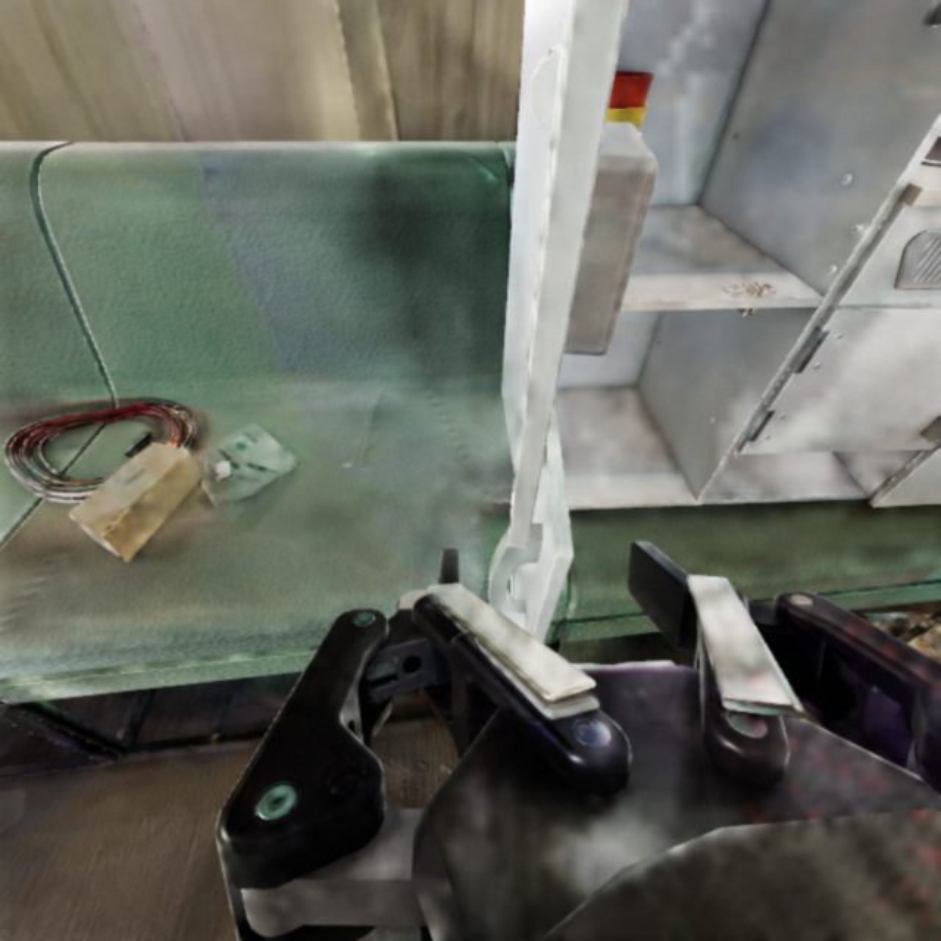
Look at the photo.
the spot at pixel (397, 568) observed depth - 54.4 cm
the spot at pixel (757, 438) along-axis offset from the jaw tips - 30.8 cm
the spot at pixel (822, 281) fingertip range - 40.5 cm
the spot at pixel (397, 568) left-right relation to gripper - left
sideways offset of the spot at pixel (757, 438) from fingertips - right: 31.9 cm
wrist-cam vertical offset from the gripper's centerline to the spot at pixel (397, 568) - down: 17.3 cm
